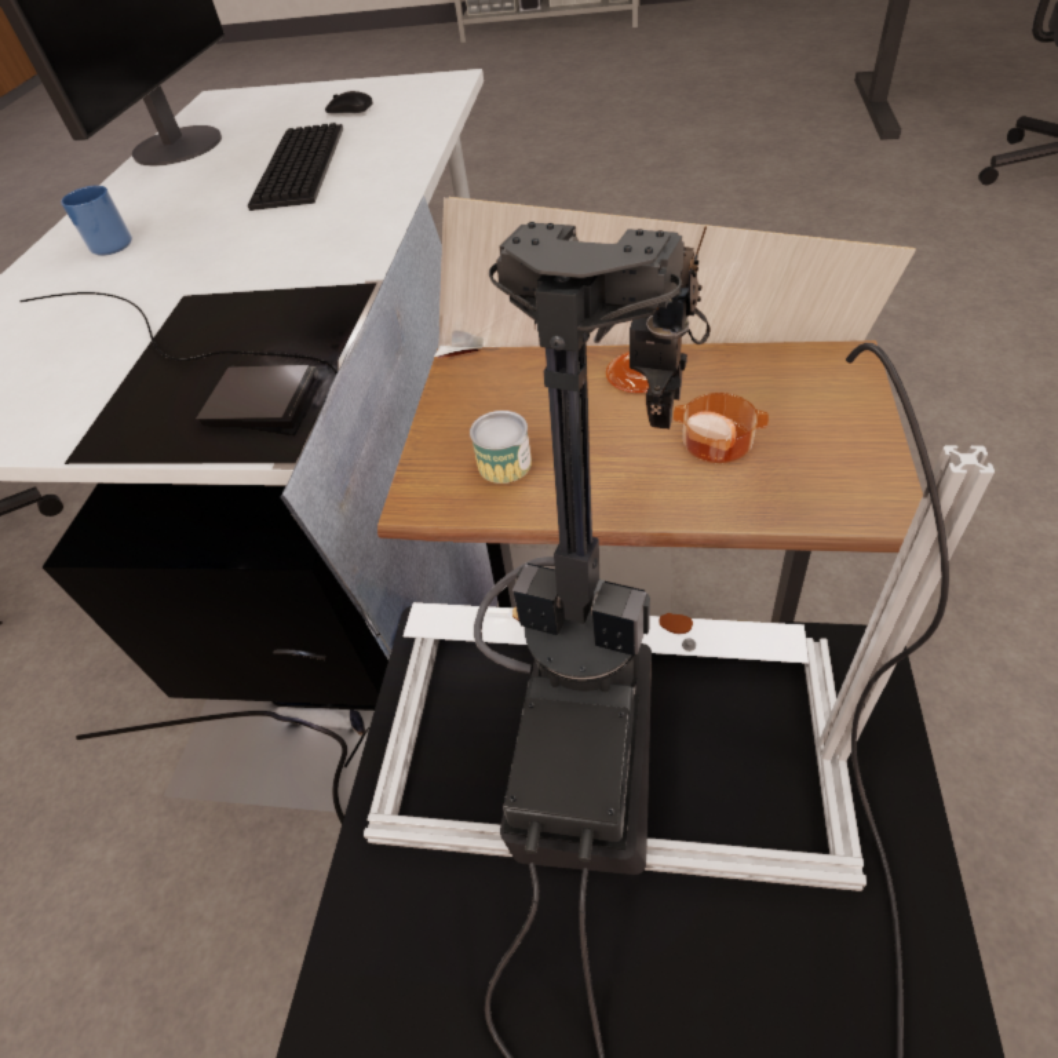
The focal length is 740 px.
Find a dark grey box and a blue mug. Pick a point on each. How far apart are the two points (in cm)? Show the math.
Dark grey box: pixel (237, 400), depth ≈ 97.8 cm
Blue mug: pixel (105, 225), depth ≈ 131.1 cm
Gap in the image plane ≈ 52.2 cm
Depth gap = 131.1 − 97.8 = 33.3 cm
Straight-line distance = √(gap in the image plane² + depth gap²) = √(52.2² + 33.3²) = 61.9 cm
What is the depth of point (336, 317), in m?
1.117
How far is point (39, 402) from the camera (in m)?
1.058
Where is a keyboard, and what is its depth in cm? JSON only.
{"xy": [289, 181], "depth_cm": 143.2}
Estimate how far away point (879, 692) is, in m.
0.538
